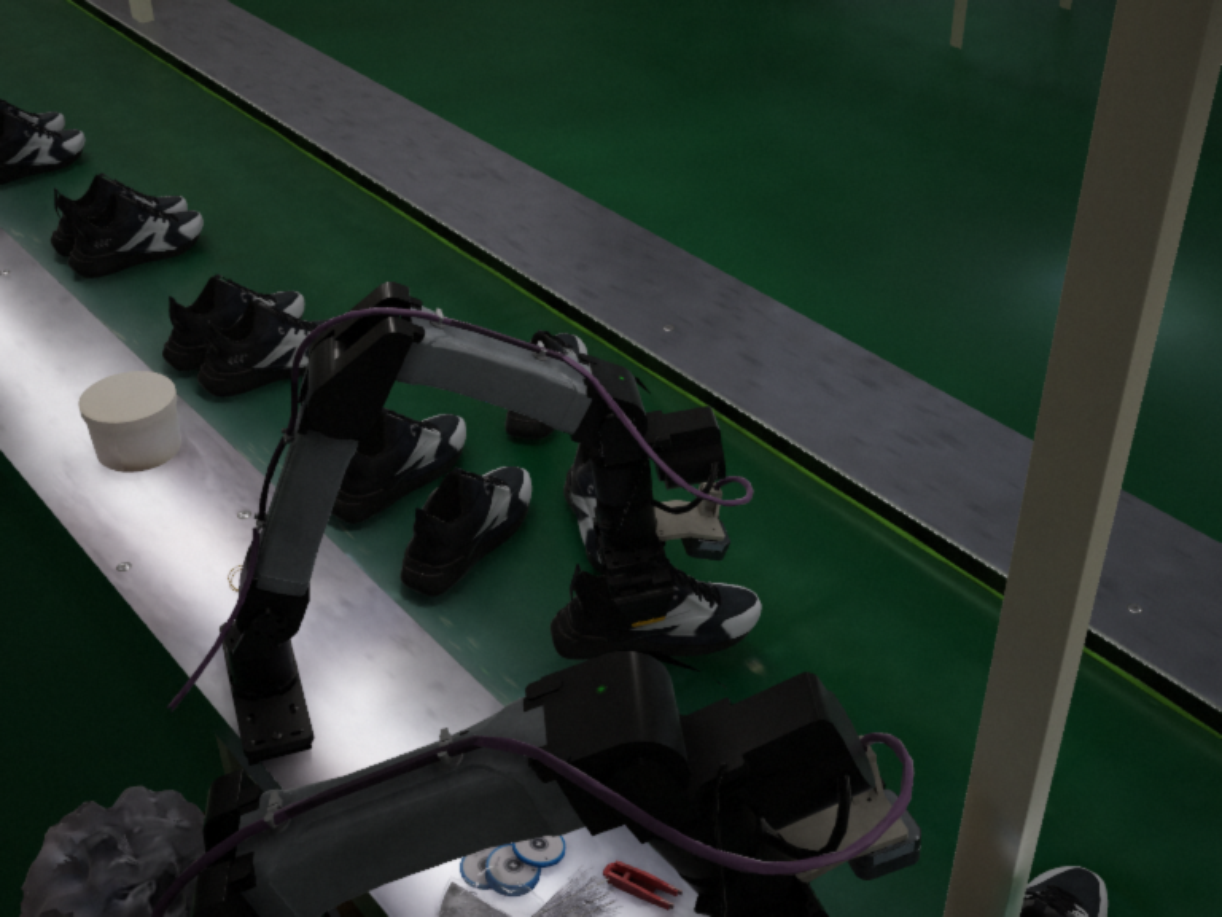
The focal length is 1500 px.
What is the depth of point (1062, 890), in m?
1.316
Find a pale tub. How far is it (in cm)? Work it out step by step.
Location: (126, 408)
Endpoints: (118, 374), (150, 469)
Span in pixels = √((150 - 118)² + (469 - 374)²) = 100 px
Physical span ≈ 13.2 cm
Distance from the camera = focal length · physical span / span in pixels = 1500 · 13.2 / 100 = 198.0 cm
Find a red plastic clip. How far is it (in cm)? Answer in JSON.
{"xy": [638, 884], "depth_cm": 135.5}
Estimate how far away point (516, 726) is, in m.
0.781
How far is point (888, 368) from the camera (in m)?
2.065
